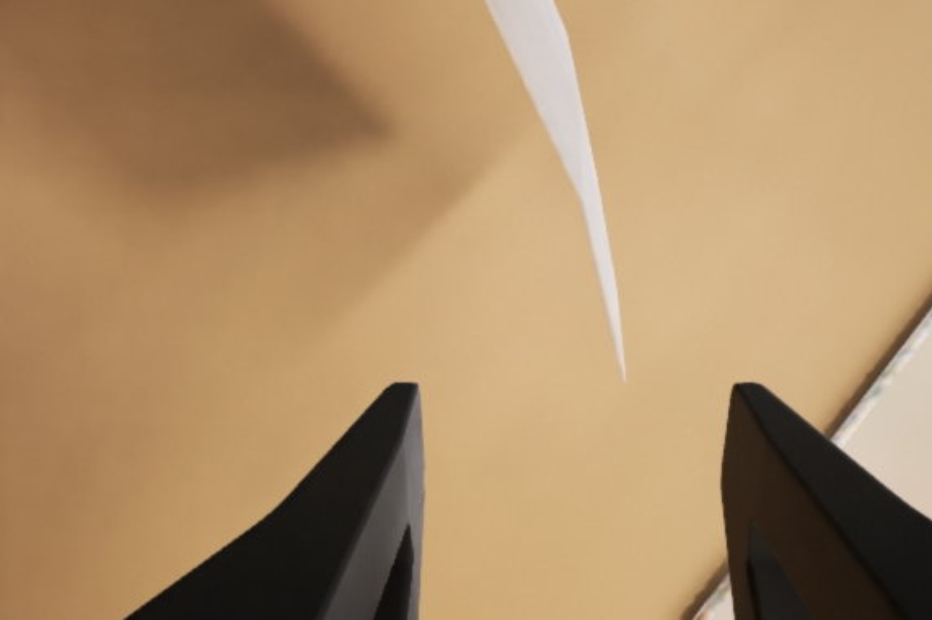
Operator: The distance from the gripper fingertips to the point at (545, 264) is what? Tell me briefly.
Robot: The point at (545, 264) lies roughly 139mm from the fingertips.
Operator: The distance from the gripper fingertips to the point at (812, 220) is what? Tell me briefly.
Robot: The point at (812, 220) lies roughly 169mm from the fingertips.
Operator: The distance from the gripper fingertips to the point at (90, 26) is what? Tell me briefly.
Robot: The point at (90, 26) lies roughly 176mm from the fingertips.
